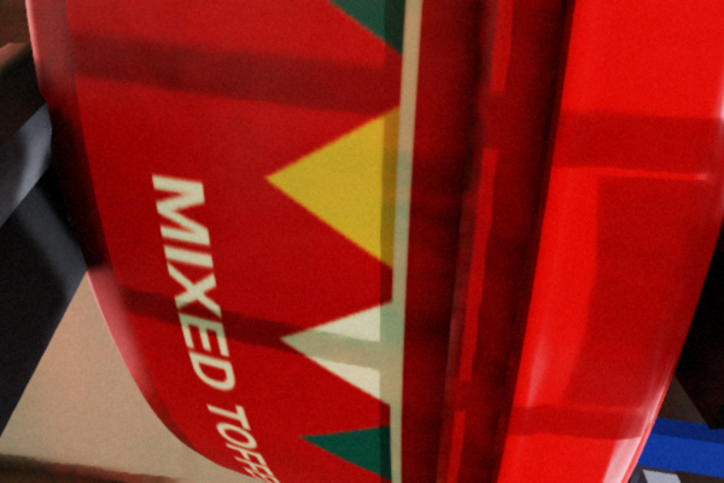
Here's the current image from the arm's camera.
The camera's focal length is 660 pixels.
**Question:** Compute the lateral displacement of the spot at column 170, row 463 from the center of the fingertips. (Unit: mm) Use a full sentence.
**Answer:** The left-right offset of the spot at column 170, row 463 with respect to the end effector is 97 millimeters left.

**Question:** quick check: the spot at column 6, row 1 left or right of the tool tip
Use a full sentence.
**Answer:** Aligning the TCP with the spot at column 6, row 1 requires a shift to the left.

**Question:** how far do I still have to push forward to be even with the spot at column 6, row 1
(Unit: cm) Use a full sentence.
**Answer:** The axial distance from the jaws to the spot at column 6, row 1 is 23.3 centimeters.

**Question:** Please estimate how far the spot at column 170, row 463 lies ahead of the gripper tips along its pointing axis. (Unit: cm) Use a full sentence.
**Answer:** Only counting the approach direction, the spot at column 170, row 463 is forward of the fingertip plane by 17.2 centimeters.

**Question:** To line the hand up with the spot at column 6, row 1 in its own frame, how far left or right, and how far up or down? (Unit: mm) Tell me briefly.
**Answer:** Move the gripper 149 millimeters left and 32 millimeters down.

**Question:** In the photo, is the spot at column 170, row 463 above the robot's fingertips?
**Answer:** No.

